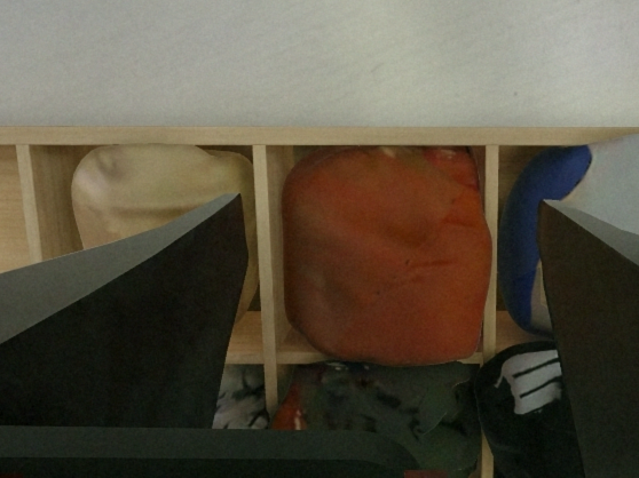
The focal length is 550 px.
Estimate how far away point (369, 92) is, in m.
0.23
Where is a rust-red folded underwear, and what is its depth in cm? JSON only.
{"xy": [411, 233], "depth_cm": 17.7}
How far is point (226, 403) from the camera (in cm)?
18.9
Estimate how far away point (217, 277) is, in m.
0.10
